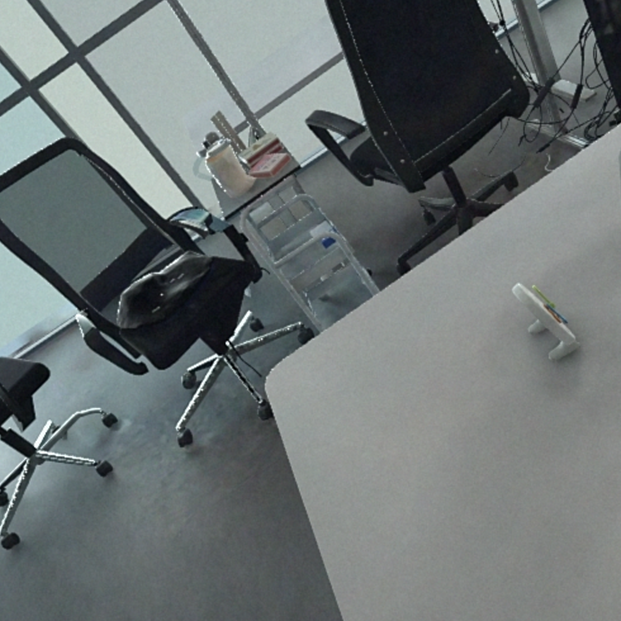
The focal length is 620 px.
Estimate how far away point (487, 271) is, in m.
0.897
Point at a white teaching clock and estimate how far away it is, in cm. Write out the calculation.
Position in the image: (532, 306)
Edge pixels: (515, 284), (568, 353)
Span in pixels = √((568 - 515)² + (353 - 284)²) = 87 px
Actual span ≈ 10.1 cm
Distance from the camera = focal length × actual span / span in pixels = 620 × 10.1 / 87 = 72.0 cm
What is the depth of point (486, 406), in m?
0.725
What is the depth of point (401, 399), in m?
0.803
